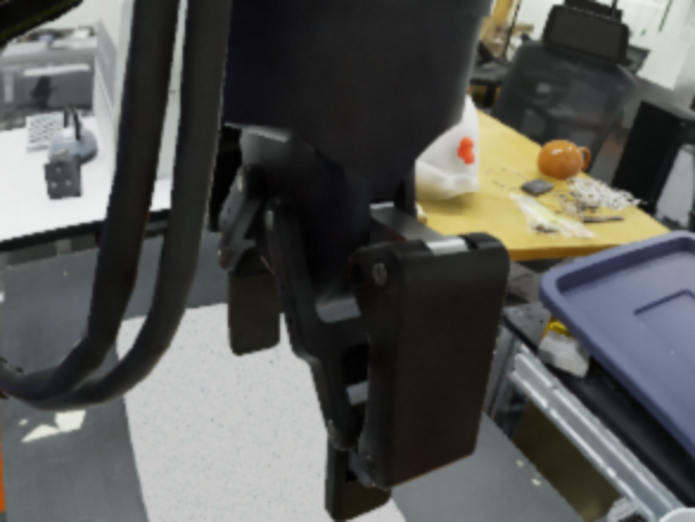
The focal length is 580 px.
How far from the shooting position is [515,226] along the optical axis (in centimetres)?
100.1

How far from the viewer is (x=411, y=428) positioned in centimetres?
12.1

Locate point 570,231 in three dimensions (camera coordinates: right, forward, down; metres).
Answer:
(0.404, 1.010, -0.062)

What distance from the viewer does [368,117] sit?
0.407 ft

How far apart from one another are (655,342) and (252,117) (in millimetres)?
525

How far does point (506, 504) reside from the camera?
0.486 meters

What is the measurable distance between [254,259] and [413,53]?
12.4 centimetres

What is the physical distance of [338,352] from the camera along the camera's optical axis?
0.147m

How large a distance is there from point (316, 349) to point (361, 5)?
0.267 ft

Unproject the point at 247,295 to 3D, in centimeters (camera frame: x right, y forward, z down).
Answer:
(-4.0, 23.1, 1.3)

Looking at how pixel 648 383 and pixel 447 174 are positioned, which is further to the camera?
pixel 447 174

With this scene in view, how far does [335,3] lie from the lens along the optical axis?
0.366 feet

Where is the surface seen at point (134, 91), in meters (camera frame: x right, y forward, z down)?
(-0.024, 0.060, -0.019)

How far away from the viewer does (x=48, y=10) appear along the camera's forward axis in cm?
8.1

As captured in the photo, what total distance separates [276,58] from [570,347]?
0.499m

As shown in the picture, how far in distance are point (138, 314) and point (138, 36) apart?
689 mm

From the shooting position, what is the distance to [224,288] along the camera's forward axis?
76.4 centimetres

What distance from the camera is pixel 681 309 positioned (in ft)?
1.849

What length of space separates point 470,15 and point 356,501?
140 mm
